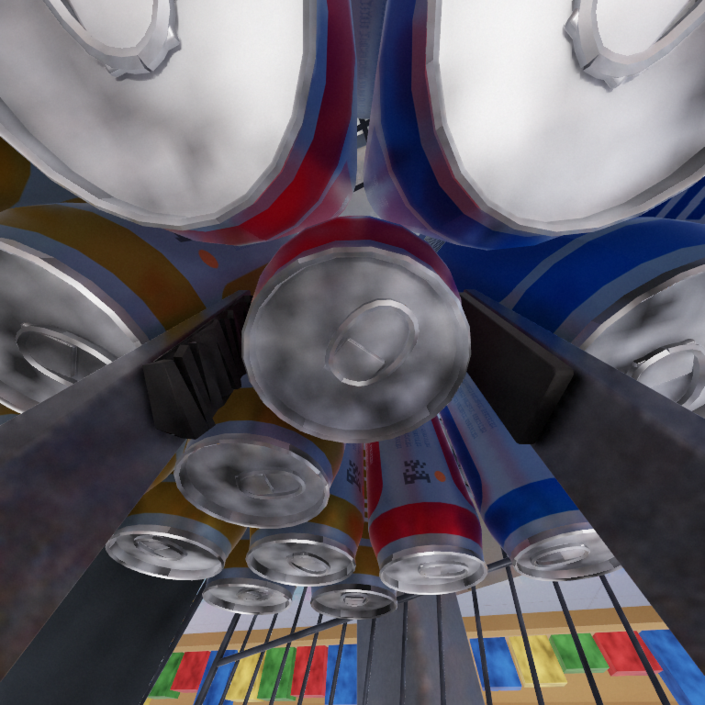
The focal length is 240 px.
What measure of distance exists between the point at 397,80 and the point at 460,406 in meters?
0.17

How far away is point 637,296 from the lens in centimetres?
4.7

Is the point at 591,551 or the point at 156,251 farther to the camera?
the point at 591,551

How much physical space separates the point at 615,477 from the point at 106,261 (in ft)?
0.34

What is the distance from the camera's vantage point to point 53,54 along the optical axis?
0.114 ft

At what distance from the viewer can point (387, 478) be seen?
14.1 cm

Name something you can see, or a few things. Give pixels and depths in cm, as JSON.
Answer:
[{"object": "can", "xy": [398, 328], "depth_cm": 5.6}]

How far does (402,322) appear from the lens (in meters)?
0.06

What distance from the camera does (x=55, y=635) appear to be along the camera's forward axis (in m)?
0.12

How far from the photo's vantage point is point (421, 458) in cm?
14.4

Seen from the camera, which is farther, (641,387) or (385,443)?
(385,443)

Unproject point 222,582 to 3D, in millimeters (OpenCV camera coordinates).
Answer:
(-74, 132, 135)

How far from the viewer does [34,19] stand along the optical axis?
0.108ft

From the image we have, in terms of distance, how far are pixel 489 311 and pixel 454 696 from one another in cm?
59.1

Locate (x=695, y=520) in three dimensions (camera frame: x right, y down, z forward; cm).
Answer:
(3.7, 1.8, 2.5)

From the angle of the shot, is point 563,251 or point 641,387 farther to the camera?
point 563,251

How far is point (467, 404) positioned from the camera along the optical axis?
0.544 feet

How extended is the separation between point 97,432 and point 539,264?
10.1cm
